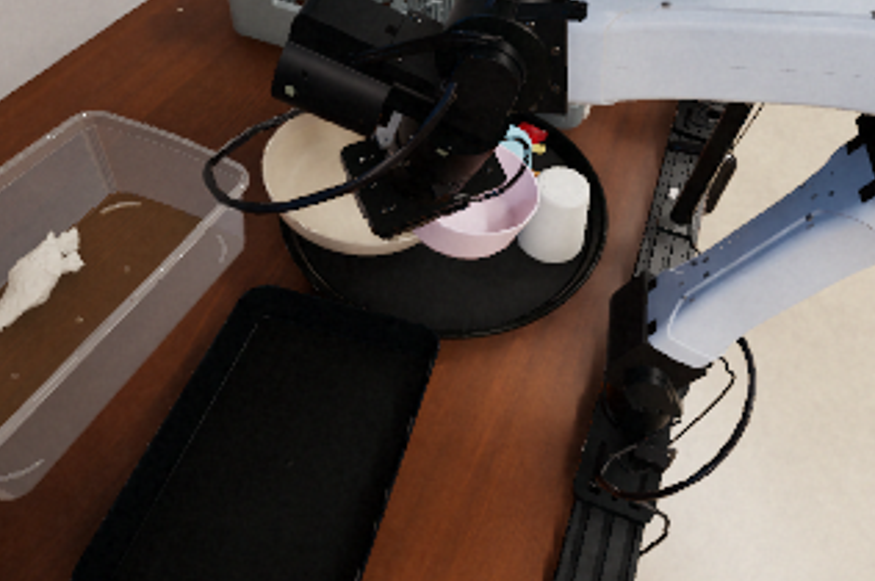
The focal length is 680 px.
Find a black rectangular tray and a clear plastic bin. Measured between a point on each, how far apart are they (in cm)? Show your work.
Black rectangular tray: at (283, 515), depth: about 53.0 cm
Clear plastic bin: at (153, 258), depth: about 66.0 cm
Offset in the image plane: about 25.9 cm
Depth offset = 66.0 - 53.0 = 13.0 cm
Straight-line distance = sqrt(offset in the image plane^2 + depth offset^2) = sqrt(25.9^2 + 13.0^2) = 29.0 cm
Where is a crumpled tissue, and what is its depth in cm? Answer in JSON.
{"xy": [20, 294], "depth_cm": 59.5}
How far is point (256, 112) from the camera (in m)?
0.82
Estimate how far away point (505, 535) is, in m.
0.55
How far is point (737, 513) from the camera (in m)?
1.34
